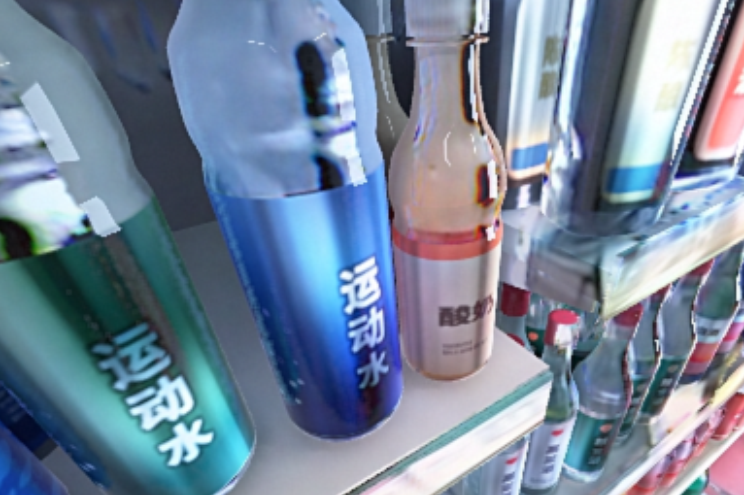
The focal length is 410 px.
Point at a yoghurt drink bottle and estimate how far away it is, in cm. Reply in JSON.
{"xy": [443, 2], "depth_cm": 13.9}
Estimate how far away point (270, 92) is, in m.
0.11
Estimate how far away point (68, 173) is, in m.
0.10
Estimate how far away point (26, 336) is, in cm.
11.2
